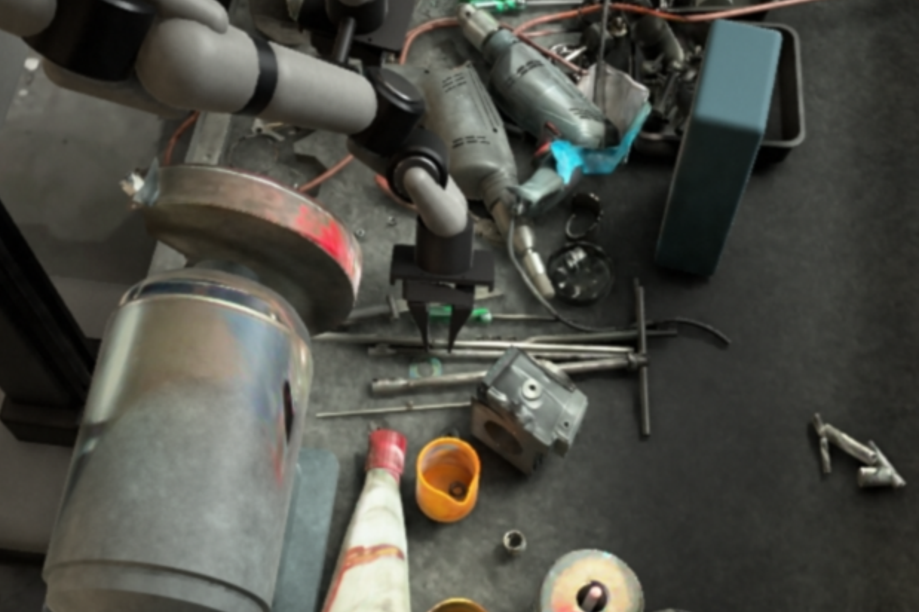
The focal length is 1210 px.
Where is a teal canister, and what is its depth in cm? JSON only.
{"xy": [731, 73], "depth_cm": 113.7}
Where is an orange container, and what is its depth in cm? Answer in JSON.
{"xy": [441, 459], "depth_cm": 120.8}
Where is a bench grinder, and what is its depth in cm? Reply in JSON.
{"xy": [155, 600], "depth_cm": 87.9}
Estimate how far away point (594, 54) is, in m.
1.439
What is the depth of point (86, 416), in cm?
95.4
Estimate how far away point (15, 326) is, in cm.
159.7
